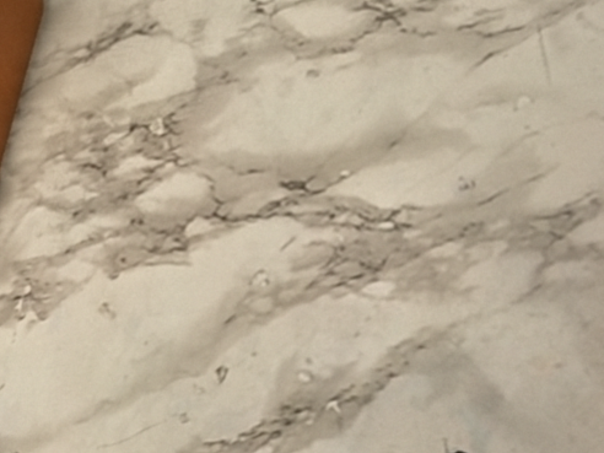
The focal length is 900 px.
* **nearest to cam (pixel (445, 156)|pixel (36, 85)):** pixel (445, 156)
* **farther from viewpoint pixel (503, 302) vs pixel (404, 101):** pixel (404, 101)
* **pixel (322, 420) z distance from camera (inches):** 13.9
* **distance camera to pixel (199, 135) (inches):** 17.9
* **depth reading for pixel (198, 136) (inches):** 17.9
